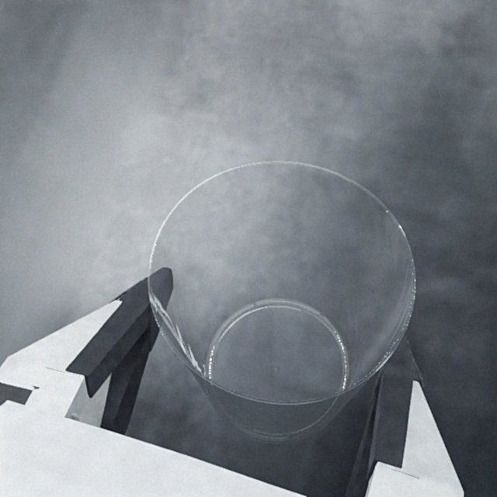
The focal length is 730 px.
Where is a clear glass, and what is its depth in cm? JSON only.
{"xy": [269, 284], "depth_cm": 28.7}
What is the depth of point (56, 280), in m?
0.31
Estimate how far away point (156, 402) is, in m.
0.29
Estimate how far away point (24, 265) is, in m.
0.31
